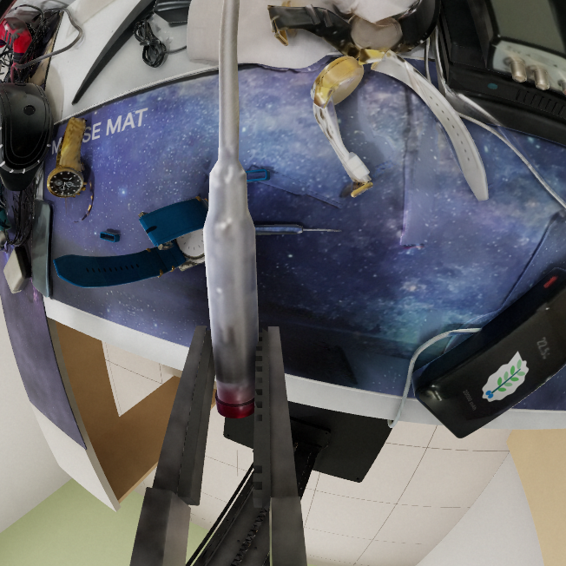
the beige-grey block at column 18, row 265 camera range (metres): 0.38
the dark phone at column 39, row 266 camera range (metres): 0.37
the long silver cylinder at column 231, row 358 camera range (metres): 0.08
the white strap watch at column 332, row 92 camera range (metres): 0.16
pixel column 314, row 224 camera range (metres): 0.23
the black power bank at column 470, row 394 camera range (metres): 0.19
